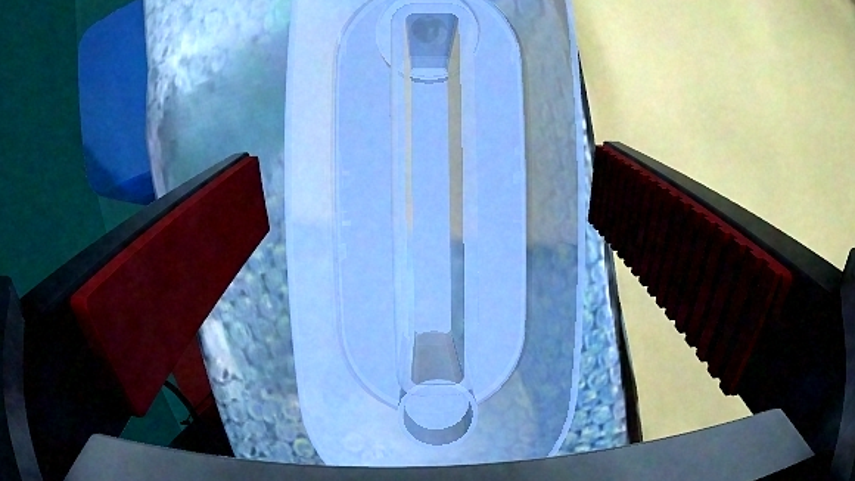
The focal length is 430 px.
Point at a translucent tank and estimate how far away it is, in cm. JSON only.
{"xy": [413, 219], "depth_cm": 14.7}
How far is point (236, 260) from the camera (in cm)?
9.0
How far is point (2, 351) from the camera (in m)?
0.02
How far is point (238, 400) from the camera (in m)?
0.19
